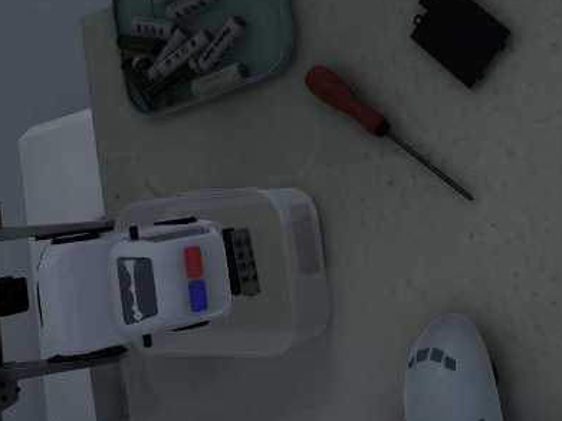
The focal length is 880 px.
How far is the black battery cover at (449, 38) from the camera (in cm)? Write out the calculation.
Real size: about 4.4 cm
Endpoints: (434, 58), (478, 4)
Size in pixels = sqrt((478 - 434)^2 + (58 - 4)^2) = 70 px
Distance = focal length * real size / size in pixels = 880 * 4.4 / 70 = 55.3 cm
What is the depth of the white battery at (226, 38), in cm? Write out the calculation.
Real size: about 5.3 cm
Endpoints: (202, 70), (242, 17)
Size in pixels = sqrt((242 - 202)^2 + (70 - 17)^2) = 66 px
Distance = focal length * real size / size in pixels = 880 * 5.3 / 66 = 70.7 cm
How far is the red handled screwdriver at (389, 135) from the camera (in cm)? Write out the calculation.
Real size: about 13.9 cm
Endpoints: (309, 71), (469, 199)
Size in pixels = sqrt((469 - 309)^2 + (199 - 71)^2) = 205 px
Distance = focal length * real size / size in pixels = 880 * 13.9 / 205 = 59.7 cm
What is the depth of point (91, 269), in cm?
55.1
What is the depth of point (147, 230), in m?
0.591
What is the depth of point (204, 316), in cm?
57.8
